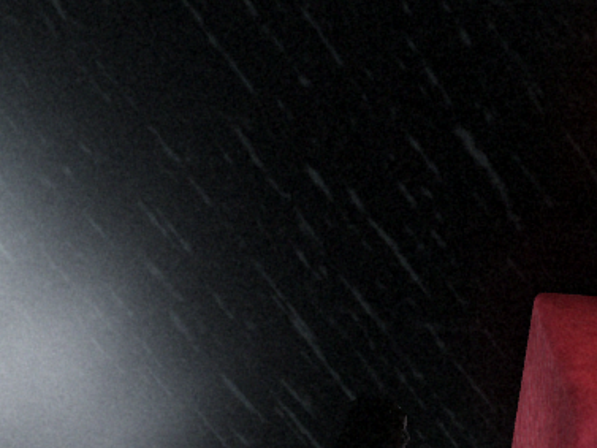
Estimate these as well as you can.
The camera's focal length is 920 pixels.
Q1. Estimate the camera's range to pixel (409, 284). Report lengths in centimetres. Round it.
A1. Pixel (409, 284) lies at roughly 14 cm from the camera.

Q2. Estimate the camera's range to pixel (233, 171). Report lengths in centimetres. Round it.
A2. Pixel (233, 171) lies at roughly 13 cm from the camera.

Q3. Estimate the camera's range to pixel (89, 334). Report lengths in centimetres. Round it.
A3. Pixel (89, 334) lies at roughly 14 cm from the camera.

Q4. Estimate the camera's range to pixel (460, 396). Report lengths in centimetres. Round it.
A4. Pixel (460, 396) lies at roughly 14 cm from the camera.

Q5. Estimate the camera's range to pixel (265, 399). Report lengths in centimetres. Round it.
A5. Pixel (265, 399) lies at roughly 15 cm from the camera.

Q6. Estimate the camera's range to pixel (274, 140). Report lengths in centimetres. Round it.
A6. Pixel (274, 140) lies at roughly 13 cm from the camera.

